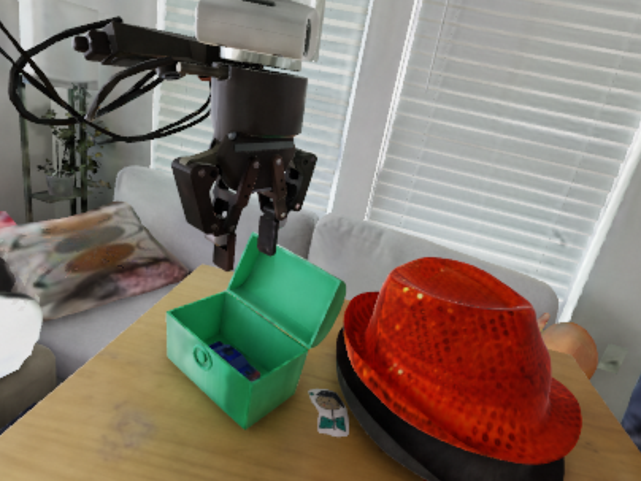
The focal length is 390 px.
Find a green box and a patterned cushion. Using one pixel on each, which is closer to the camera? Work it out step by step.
Green box: pixel (294, 291), depth ≈ 45.2 cm
Patterned cushion: pixel (75, 264), depth ≈ 124.8 cm
Compare the depths: 45.2 < 124.8
Closer to the camera: green box
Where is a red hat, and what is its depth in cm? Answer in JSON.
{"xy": [467, 329], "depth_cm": 34.8}
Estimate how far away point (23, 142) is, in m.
1.649
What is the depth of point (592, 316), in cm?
149.2
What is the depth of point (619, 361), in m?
1.507
